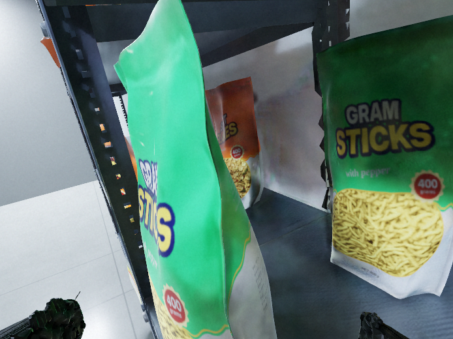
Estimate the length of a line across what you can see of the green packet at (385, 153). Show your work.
Physical span ~ 27.8 cm
Edges: (347, 270), (430, 19)
Span in the image = sqrt((430 - 347)**2 + (270 - 19)**2) = 264 px
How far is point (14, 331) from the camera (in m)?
0.067
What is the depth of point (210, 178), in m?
0.132
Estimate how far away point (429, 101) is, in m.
0.245
